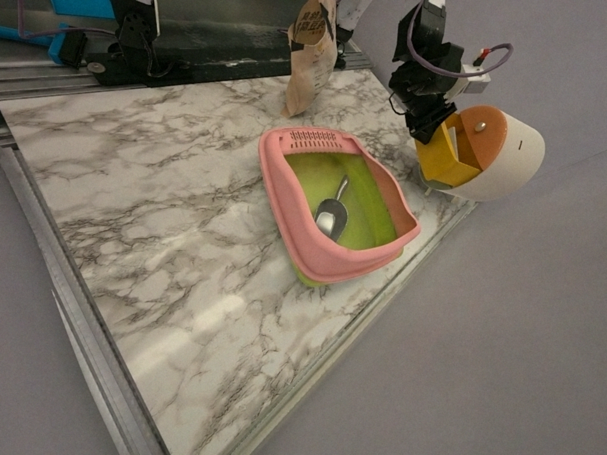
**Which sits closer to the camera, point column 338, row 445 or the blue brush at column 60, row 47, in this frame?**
Point column 338, row 445, it seems.

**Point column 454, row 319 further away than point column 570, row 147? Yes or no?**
No.

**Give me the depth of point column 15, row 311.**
Maybe 24.7 cm.

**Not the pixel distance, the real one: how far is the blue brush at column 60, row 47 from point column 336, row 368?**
Estimated: 85.5 cm.

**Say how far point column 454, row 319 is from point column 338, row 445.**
About 24.4 cm, straight-line.

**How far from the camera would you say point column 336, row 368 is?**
Roughly 37.8 cm from the viewpoint.

